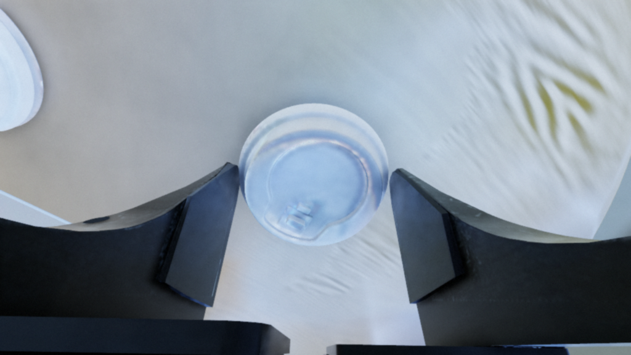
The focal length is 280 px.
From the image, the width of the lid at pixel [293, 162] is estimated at 7.7 cm.
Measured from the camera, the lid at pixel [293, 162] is 13.2 cm away.
